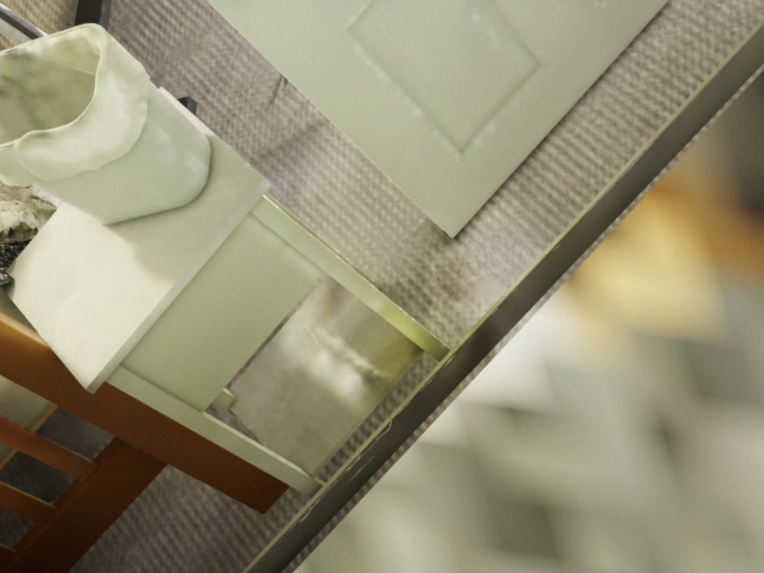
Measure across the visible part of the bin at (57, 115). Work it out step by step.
Actual size ≈ 22.9 cm
Edge pixels: (34, 185), (144, 69)
Size in pixels = sqrt((144 - 34)^2 + (185 - 69)^2) = 160 px
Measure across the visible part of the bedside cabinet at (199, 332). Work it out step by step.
Actual size ≈ 36.4 cm
Edge pixels: (138, 399), (302, 221)
Size in pixels = sqrt((302 - 138)^2 + (399 - 221)^2) = 242 px
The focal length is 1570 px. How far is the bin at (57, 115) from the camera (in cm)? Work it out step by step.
Depth = focal length * actual size / size in pixels = 1570 * 22.9 / 160 = 224.7 cm
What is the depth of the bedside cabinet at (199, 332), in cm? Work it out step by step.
Depth = focal length * actual size / size in pixels = 1570 * 36.4 / 242 = 236.1 cm
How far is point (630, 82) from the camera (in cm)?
281.7
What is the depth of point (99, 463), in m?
2.575
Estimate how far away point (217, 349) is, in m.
2.411
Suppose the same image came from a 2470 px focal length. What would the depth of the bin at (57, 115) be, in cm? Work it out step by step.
Depth = focal length * actual size / size in pixels = 2470 * 22.9 / 160 = 353.5 cm
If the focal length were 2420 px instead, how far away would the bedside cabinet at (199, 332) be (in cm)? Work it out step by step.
Depth = focal length * actual size / size in pixels = 2420 * 36.4 / 242 = 364.0 cm
